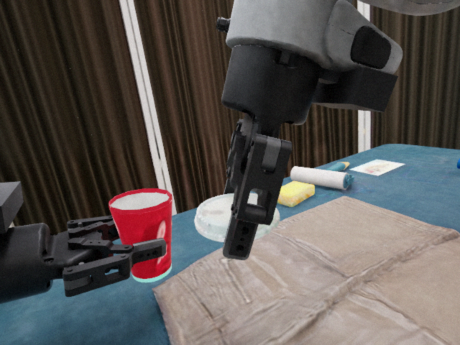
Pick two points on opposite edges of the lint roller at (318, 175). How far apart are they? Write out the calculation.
Physical span ≈ 17.2 cm
Edges: (290, 175), (353, 175)
Span in pixels = 353 - 290 = 63 px
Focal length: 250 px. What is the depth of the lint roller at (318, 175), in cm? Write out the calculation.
Distance = focal length · physical span / span in pixels = 250 · 17.2 / 63 = 68.3 cm
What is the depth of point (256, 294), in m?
0.362
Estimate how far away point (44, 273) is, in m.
0.252
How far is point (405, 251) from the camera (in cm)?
40.4
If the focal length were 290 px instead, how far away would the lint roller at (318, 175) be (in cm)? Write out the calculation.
Distance = focal length · physical span / span in pixels = 290 · 17.2 / 63 = 79.2 cm
